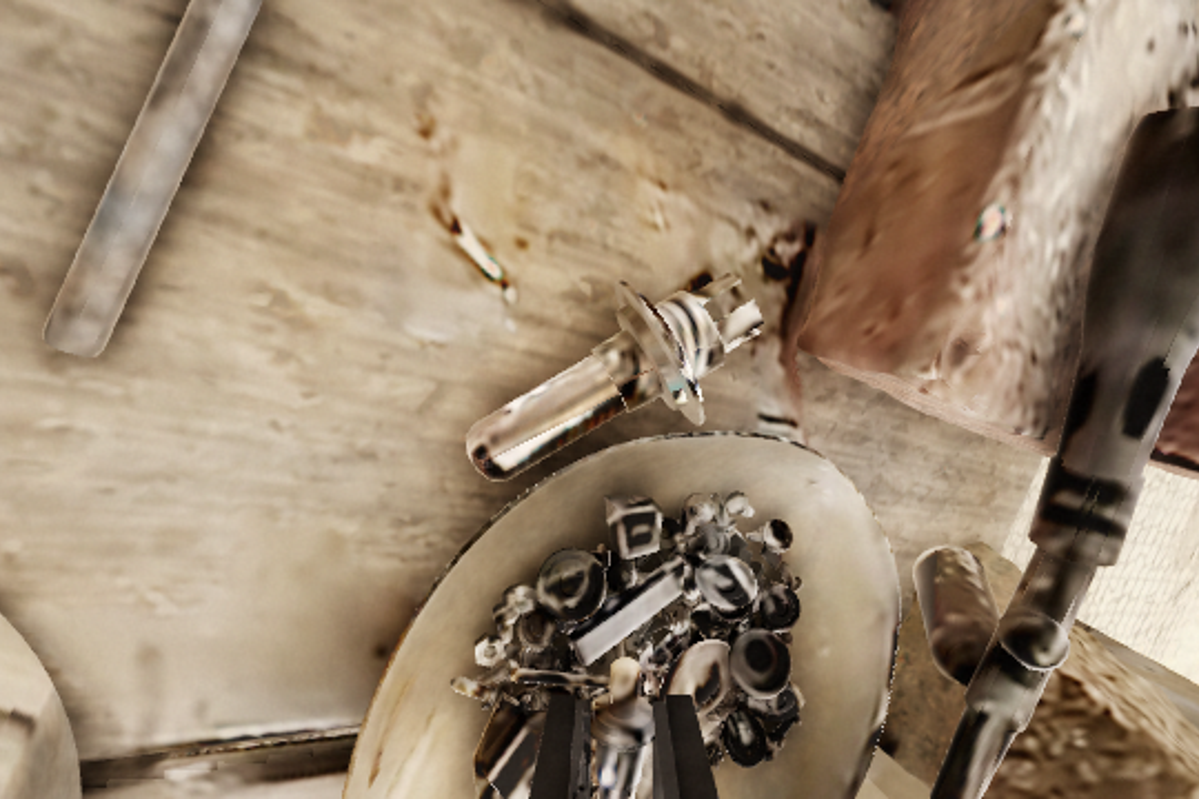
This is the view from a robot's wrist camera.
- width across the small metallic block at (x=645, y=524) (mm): 16
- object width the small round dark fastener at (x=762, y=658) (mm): 22
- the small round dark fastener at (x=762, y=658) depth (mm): 215
